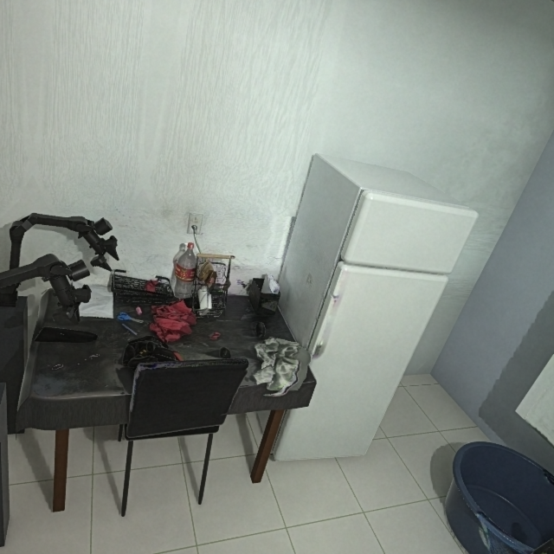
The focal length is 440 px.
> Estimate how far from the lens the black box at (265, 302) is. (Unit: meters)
2.49
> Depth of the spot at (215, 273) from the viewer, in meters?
2.30
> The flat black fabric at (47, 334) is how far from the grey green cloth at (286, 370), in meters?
1.07
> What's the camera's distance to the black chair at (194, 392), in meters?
1.77
